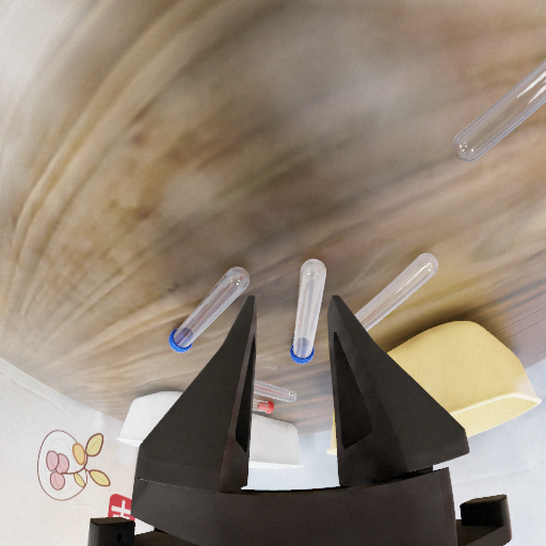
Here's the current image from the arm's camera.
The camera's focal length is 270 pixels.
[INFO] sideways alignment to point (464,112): Right 2 inches.
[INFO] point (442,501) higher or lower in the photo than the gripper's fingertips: Lower.
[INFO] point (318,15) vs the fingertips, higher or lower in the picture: Higher.
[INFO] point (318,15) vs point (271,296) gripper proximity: Point (271,296).
